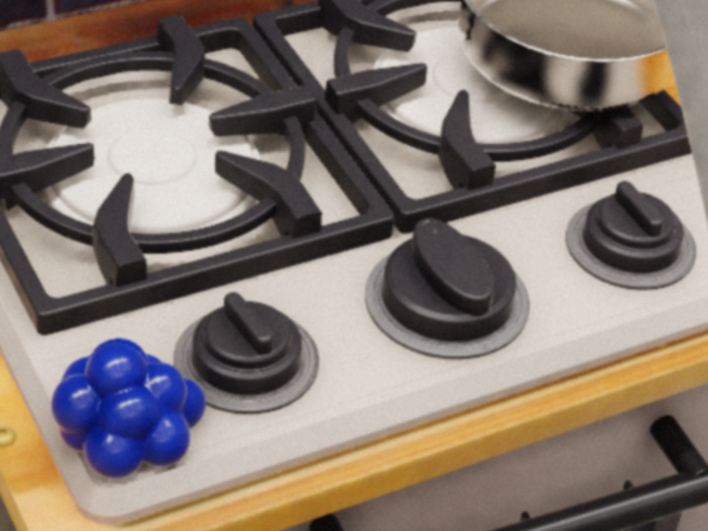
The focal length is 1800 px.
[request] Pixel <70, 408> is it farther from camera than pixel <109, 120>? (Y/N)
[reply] N
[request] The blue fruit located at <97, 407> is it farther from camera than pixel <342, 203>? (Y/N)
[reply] N
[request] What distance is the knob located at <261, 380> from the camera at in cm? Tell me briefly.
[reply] About 63.0 cm from the camera.
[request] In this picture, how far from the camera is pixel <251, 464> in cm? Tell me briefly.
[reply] About 62.3 cm.
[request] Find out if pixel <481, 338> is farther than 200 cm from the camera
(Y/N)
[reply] N
